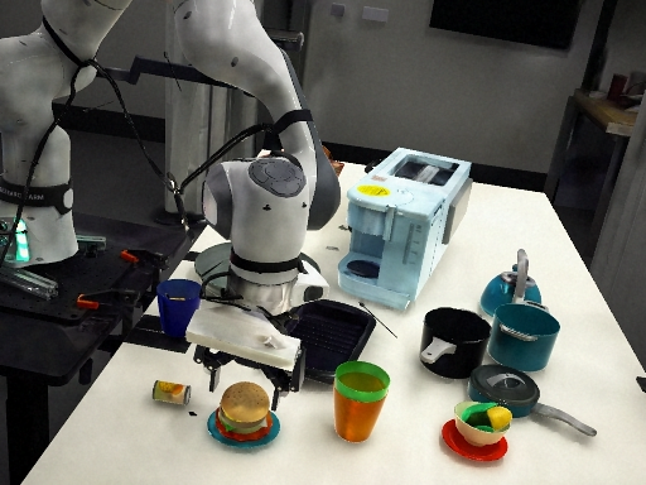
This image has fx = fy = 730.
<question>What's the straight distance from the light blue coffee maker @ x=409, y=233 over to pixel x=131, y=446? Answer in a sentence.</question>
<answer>They're about 2.1 ft apart.</answer>
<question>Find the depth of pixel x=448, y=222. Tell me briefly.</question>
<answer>Somewhere near 5.1 ft.</answer>
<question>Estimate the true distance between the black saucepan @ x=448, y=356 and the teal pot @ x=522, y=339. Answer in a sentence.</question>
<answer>I get 0.4 ft.</answer>
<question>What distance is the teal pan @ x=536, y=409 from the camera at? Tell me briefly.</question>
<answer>3.7 ft, roughly.</answer>
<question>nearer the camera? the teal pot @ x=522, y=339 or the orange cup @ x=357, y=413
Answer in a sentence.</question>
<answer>That's the orange cup.</answer>
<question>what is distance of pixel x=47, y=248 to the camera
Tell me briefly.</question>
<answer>4.3 ft or so.</answer>
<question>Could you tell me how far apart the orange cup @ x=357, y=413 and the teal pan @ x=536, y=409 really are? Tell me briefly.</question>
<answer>Roughly 1.0 ft in a straight line.</answer>
